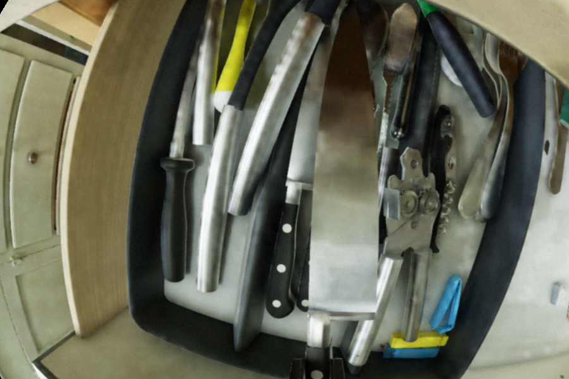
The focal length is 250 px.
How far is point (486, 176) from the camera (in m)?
0.195
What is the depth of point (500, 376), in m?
0.218
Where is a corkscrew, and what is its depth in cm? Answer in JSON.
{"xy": [441, 150], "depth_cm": 19.3}
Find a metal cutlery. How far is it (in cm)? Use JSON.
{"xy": [473, 201], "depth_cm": 19.9}
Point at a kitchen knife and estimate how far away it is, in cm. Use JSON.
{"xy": [353, 261], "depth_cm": 13.0}
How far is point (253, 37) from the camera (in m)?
0.193
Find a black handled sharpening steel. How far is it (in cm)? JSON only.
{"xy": [173, 229], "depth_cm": 18.5}
